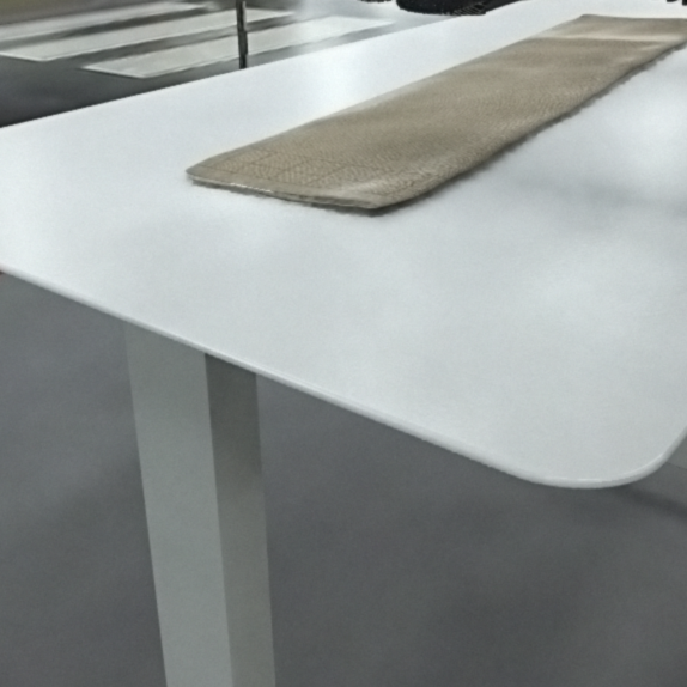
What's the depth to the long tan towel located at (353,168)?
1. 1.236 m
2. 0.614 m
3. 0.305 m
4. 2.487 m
2
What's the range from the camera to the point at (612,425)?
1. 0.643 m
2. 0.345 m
2
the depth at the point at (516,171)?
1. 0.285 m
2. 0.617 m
2
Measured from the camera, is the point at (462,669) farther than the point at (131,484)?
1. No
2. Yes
1
